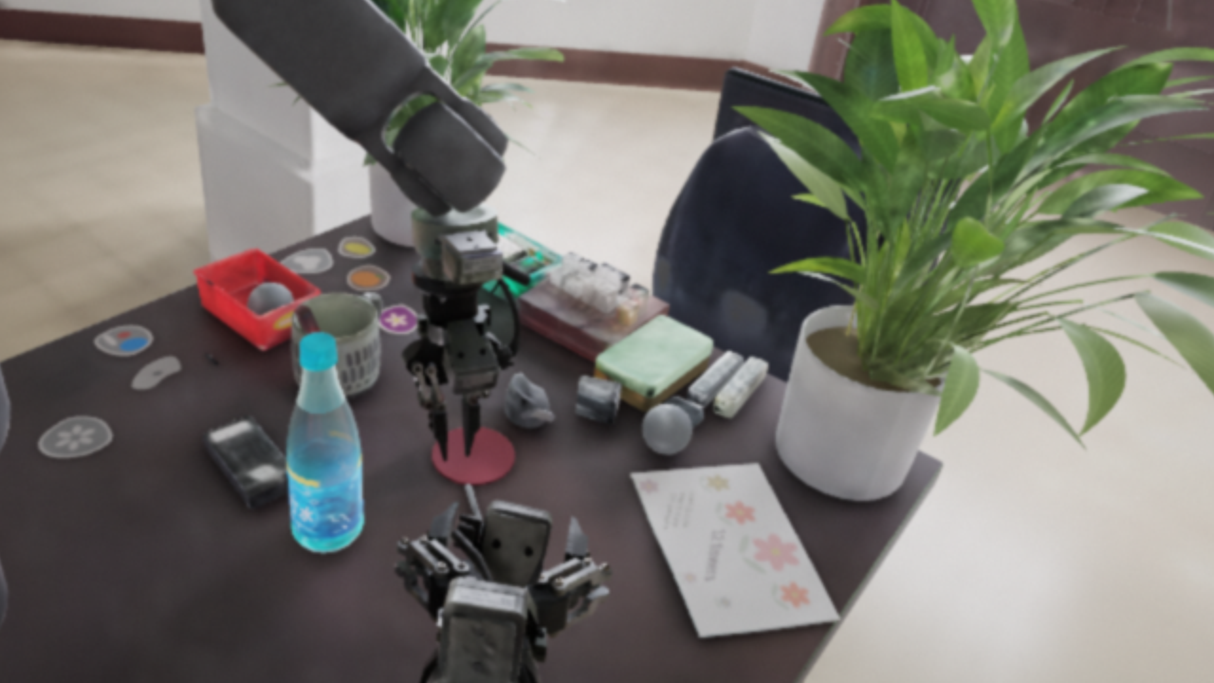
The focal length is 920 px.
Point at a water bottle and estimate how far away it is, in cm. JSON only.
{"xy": [338, 471], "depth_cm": 81.9}
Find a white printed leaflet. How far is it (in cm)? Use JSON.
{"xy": [738, 558], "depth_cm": 90.7}
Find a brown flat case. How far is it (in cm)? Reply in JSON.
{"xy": [547, 308], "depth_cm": 119.7}
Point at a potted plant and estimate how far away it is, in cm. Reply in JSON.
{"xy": [886, 370], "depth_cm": 94.6}
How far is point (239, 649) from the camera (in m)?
0.777
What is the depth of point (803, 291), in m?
1.453
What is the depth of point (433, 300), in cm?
81.7
